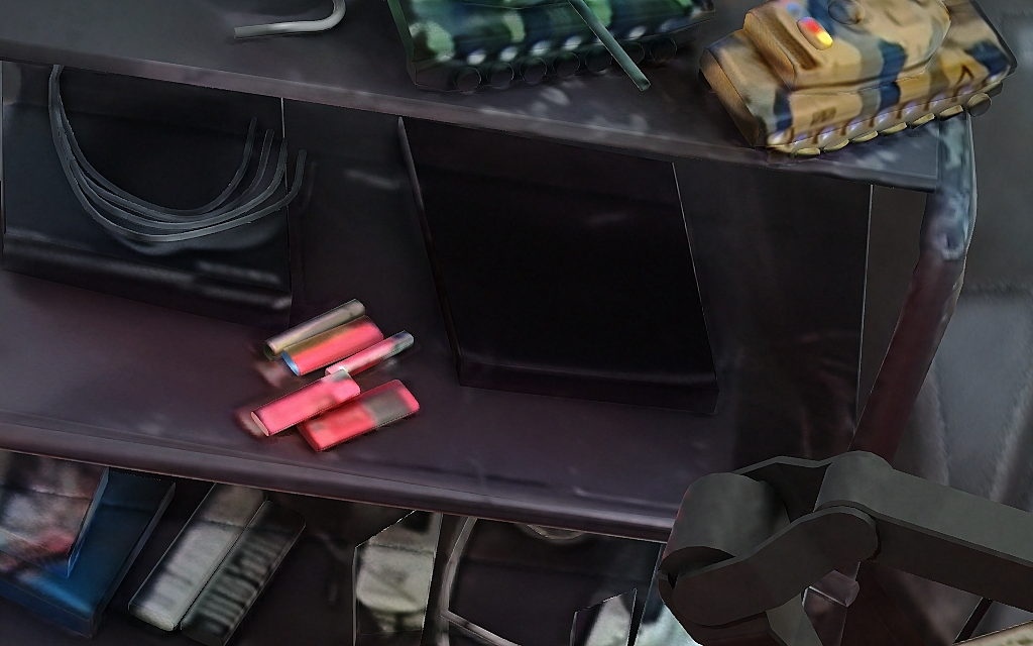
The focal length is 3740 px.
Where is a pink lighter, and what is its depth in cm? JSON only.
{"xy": [277, 417], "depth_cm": 260.0}
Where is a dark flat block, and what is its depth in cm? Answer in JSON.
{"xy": [213, 628], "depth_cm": 278.0}
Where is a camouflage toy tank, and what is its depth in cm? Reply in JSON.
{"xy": [794, 75], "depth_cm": 246.5}
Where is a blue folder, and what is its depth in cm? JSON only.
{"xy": [144, 501], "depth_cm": 285.8}
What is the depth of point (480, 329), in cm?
267.8
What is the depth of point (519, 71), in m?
2.516
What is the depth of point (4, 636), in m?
2.786
